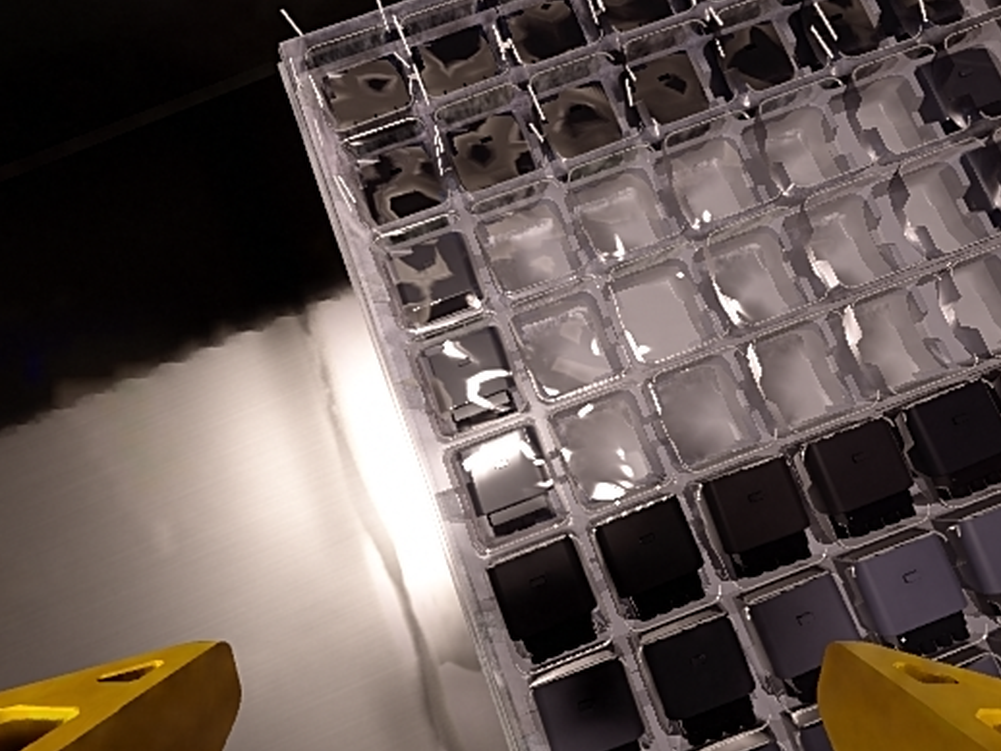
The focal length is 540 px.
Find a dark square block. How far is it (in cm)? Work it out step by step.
Position in the image: (659, 558)
Endpoints: (609, 578), (695, 542)
Size in pixels = sqrt((695 - 609)^2 + (578 - 542)^2) = 93 px
Actual size: about 4.9 cm
Depth = focal length * actual size / size in pixels = 540 * 4.9 / 93 = 28.5 cm
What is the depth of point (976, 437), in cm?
28.7
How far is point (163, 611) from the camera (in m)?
0.365
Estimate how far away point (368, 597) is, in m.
0.364
